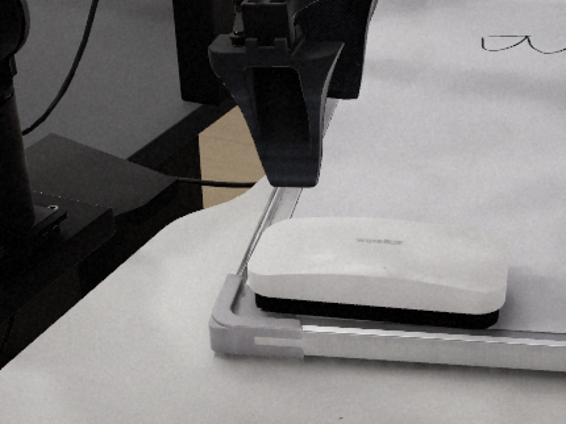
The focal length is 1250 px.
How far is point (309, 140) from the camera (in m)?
0.55
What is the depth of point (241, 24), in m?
0.55
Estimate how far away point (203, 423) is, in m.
0.58
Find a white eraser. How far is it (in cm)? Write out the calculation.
Pixel: (337, 249)
Endpoints: (250, 258), (506, 280)
Span in the image = √((506 - 250)² + (280 - 258)²) = 257 px
Real span ≈ 12.9 cm
Distance from the camera = focal length × real span / span in the image = 1250 × 12.9 / 257 = 62.7 cm
